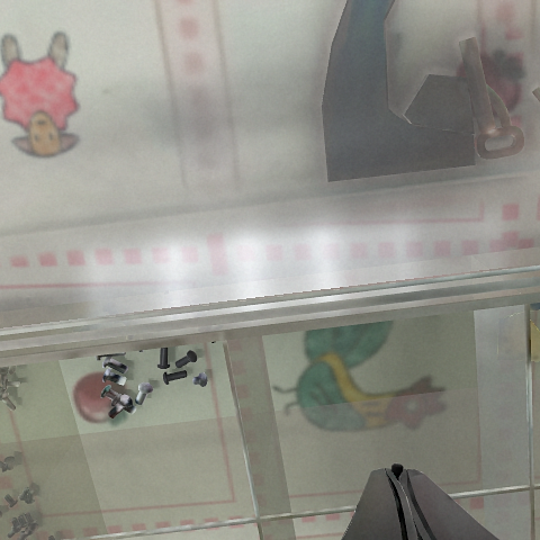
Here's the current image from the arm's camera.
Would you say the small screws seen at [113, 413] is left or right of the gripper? Left
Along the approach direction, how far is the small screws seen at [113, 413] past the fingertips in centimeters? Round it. 6 centimetres
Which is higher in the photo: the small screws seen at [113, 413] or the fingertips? The small screws seen at [113, 413]
